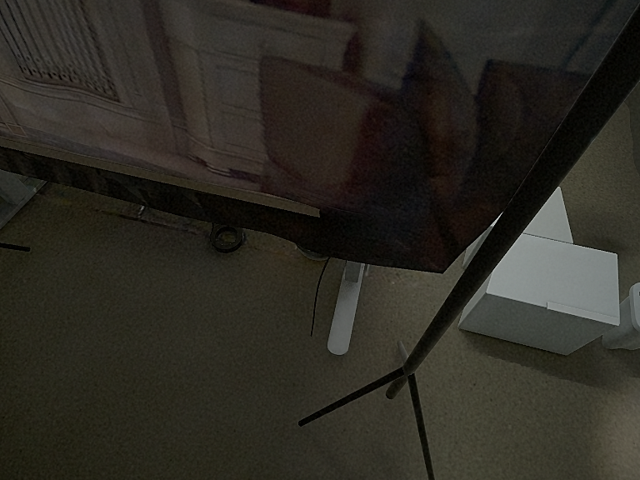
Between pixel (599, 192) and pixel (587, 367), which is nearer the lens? pixel (587, 367)
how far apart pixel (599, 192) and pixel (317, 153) roughly 1.74 metres
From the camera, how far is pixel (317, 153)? roughly 0.54 metres
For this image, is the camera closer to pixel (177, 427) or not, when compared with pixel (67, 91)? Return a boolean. false
